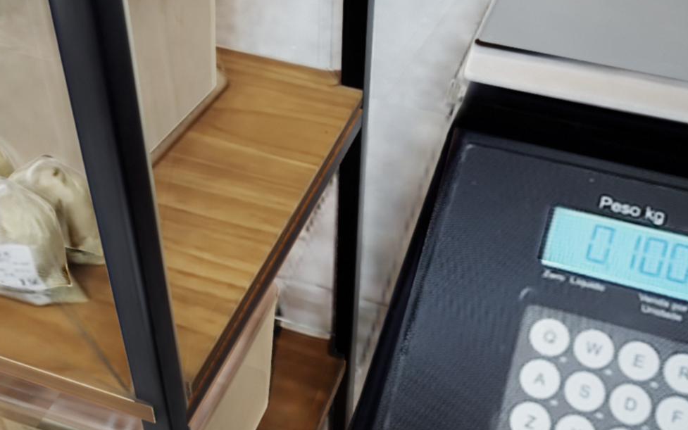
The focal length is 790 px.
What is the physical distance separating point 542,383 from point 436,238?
0.068m

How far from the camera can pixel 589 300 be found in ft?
0.967

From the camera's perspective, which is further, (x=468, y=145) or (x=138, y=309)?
(x=138, y=309)

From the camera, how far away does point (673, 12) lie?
35.6 centimetres

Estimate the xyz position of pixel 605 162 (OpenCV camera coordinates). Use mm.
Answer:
(104, -21, 315)

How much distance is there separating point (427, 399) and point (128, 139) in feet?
0.502

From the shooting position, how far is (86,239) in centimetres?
49.2

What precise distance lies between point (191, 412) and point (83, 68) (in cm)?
24.1

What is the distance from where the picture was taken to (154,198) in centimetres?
34.9

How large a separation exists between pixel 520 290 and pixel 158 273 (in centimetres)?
17.0

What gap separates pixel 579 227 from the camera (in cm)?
30.5

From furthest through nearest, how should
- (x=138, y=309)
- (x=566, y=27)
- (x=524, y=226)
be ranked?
(x=138, y=309)
(x=566, y=27)
(x=524, y=226)

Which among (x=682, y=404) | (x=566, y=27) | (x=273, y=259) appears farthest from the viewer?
(x=273, y=259)

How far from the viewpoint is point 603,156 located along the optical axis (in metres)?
0.318

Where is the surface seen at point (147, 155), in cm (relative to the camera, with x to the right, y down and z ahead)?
(-8.2, -2.5, 33.3)

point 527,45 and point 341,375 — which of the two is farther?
point 341,375

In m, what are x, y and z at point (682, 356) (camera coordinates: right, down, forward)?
(0.121, 0.051, 0.283)

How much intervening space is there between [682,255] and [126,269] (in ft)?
0.764

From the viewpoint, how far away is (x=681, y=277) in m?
0.293

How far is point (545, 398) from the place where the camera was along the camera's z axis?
0.285m

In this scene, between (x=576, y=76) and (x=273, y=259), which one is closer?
(x=576, y=76)

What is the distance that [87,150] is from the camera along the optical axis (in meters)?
0.316

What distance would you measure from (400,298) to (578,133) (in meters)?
0.101
